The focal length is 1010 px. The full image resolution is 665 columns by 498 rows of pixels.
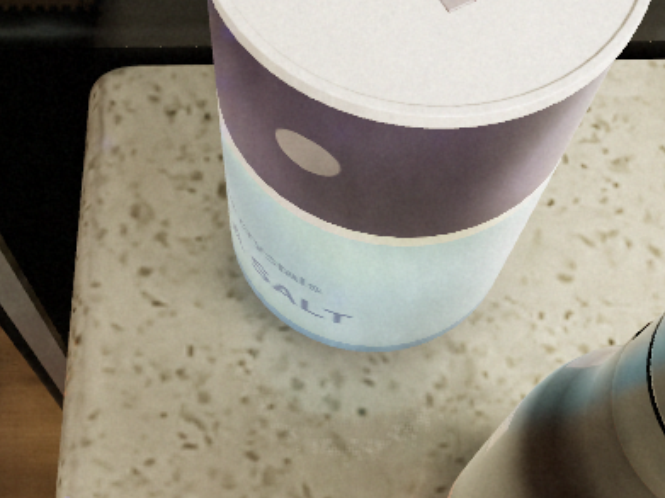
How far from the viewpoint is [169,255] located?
1.005ft

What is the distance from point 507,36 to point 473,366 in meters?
0.142

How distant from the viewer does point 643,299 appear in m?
0.309

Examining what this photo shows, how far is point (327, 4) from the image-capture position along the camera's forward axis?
0.176m

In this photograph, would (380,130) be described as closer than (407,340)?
Yes

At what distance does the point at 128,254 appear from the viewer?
0.306 metres

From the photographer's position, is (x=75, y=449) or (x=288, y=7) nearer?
(x=288, y=7)

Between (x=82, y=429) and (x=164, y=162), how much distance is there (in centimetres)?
8.5

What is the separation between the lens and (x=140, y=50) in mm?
328

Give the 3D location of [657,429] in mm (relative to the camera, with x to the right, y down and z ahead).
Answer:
(43, 24, 141)

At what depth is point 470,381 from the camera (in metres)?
0.297

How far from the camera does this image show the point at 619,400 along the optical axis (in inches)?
6.06

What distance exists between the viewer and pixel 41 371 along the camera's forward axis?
2.192 feet

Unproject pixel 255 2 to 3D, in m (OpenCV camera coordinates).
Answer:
(-0.014, -0.044, 0.176)

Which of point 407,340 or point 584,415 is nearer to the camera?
point 584,415

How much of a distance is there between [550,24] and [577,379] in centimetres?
6.3

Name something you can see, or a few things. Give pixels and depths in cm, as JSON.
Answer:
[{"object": "canister", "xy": [386, 4], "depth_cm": 17.7}]

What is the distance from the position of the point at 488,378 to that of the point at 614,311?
4.4cm
